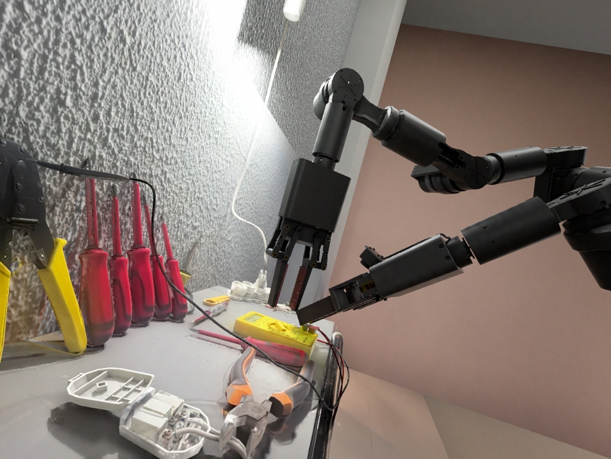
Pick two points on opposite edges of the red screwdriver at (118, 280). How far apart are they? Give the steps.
Actual span ≈ 16.9 cm
Edge pixels: (112, 196), (123, 331)
Apparent span = sqrt((123 - 112)^2 + (331 - 196)^2) = 135 px
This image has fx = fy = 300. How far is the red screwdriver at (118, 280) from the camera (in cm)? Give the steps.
Depth = focal length * actual span / apparent span = 300 * 16.9 / 135 = 37.6 cm
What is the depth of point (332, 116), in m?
0.473
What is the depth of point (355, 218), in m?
2.274
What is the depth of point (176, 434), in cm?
21.4
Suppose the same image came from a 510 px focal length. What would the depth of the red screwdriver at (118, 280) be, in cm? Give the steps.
Depth = focal length * actual span / apparent span = 510 * 16.9 / 135 = 63.8 cm
